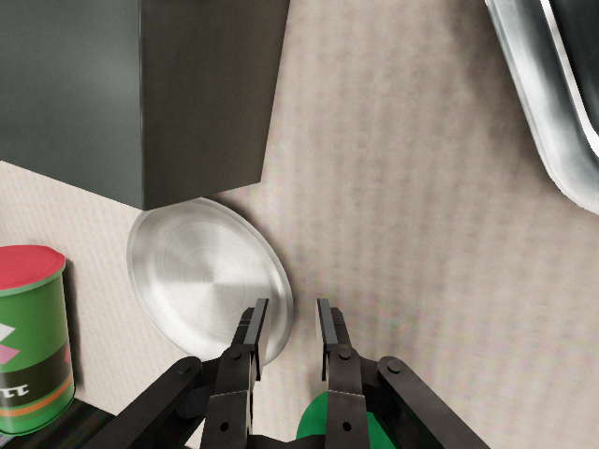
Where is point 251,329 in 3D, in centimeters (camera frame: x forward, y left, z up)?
(11.4, 2.3, -5.1)

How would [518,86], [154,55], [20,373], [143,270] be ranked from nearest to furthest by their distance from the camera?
[154,55], [518,86], [143,270], [20,373]

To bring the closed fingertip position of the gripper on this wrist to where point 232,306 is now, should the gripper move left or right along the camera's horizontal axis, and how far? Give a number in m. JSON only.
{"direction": "left", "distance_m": 0.049}

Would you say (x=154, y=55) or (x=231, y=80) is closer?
(x=154, y=55)

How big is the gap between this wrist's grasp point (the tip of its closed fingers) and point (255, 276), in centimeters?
4.6

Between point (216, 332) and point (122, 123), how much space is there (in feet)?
0.59

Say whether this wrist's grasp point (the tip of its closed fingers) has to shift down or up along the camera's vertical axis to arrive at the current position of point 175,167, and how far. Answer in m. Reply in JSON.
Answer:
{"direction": "up", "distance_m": 0.074}

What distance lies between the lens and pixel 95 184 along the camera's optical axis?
7.8cm

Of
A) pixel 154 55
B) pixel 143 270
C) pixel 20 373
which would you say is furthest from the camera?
pixel 20 373

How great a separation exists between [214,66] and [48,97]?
0.171 ft

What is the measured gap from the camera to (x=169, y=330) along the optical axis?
0.20m

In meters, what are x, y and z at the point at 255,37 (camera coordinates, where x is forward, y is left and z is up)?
(0.101, 0.019, 0.080)

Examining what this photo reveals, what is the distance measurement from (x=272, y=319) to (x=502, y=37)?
0.19 metres

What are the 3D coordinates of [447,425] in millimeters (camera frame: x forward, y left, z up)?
(73, -46, -62)

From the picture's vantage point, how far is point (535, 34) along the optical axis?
82 millimetres

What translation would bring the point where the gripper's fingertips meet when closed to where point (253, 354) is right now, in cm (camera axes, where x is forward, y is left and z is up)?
(-3.3, 1.7, -0.3)

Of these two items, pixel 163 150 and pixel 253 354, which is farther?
pixel 253 354

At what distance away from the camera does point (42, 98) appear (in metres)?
0.07

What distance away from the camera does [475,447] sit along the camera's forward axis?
6.8 cm

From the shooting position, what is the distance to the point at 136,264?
0.19 m

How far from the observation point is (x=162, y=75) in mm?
67

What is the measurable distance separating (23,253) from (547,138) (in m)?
0.39

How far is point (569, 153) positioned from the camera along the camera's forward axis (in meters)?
0.09

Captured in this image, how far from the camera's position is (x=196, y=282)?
0.625ft

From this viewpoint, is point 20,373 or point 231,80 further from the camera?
point 20,373

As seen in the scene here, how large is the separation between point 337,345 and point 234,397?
0.151 ft

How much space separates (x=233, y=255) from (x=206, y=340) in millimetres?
89
